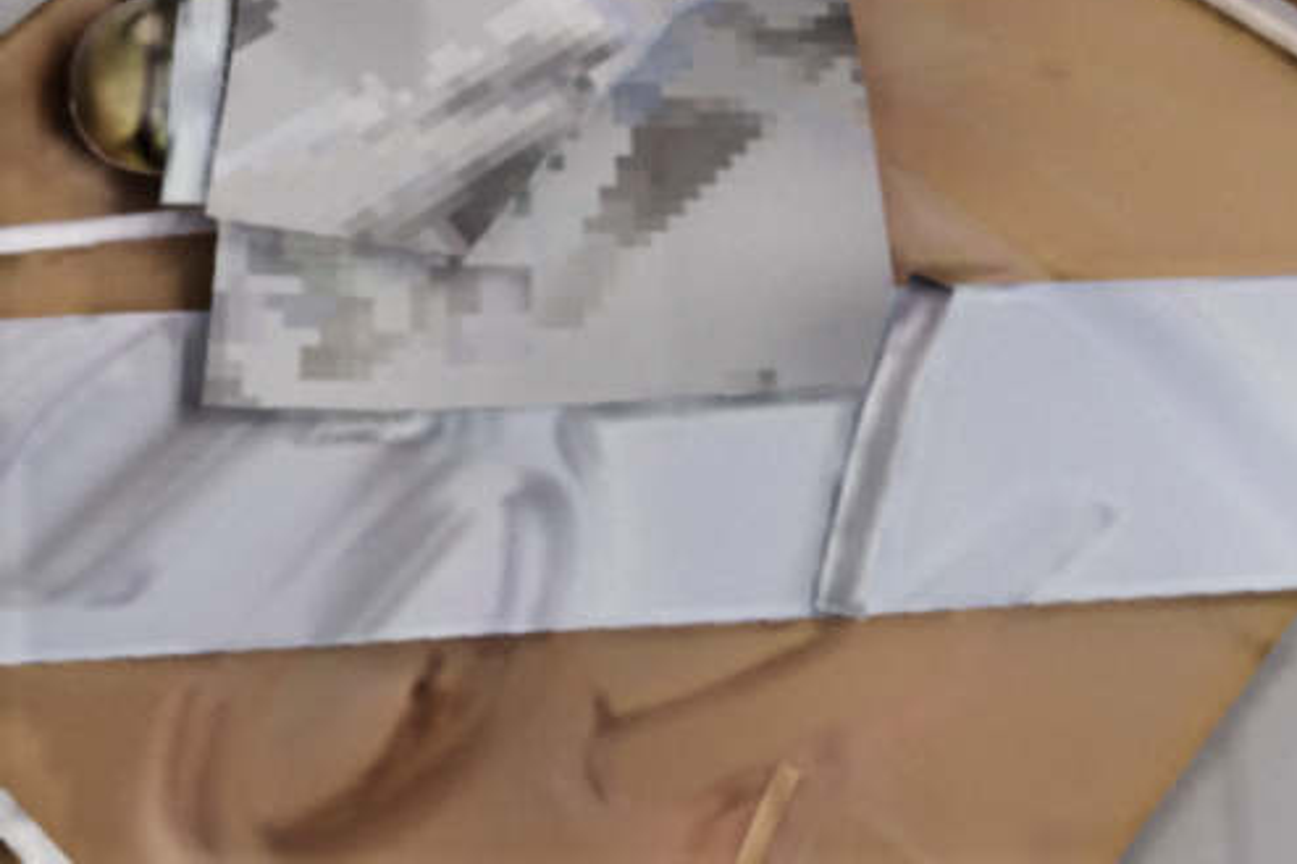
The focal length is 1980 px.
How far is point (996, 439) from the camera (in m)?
0.414
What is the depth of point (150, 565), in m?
0.385
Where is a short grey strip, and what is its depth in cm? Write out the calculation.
Position in the image: (901, 384)
Opposite edges: (836, 614), (928, 278)
Apparent size = √((928 - 836)² + (614 - 278)²) = 348 px
Actual size ≈ 7.5 cm
Distance = focal length × actual size / apparent size = 1980 × 7.5 / 348 = 42.7 cm
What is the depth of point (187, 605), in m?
0.382
